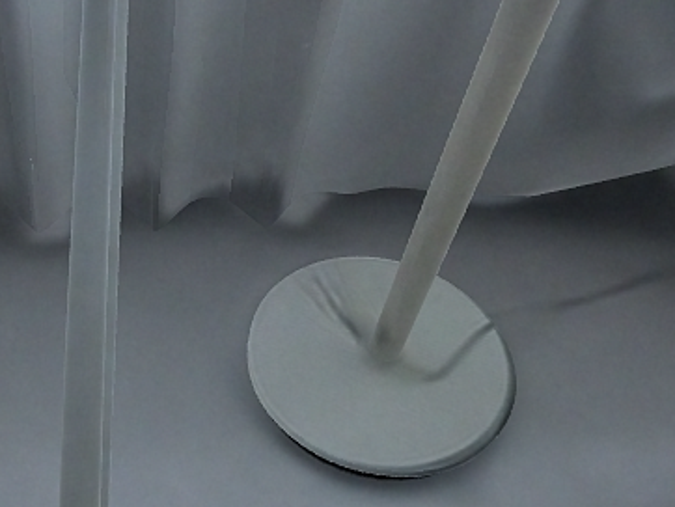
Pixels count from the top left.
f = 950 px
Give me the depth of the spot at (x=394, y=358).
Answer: It's about 1.136 m away.
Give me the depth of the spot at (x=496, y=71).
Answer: It's about 0.811 m away.
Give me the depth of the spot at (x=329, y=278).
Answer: It's about 1.222 m away.
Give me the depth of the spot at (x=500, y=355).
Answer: It's about 1.188 m away.
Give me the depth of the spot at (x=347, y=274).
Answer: It's about 1.232 m away.
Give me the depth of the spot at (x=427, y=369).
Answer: It's about 1.147 m away.
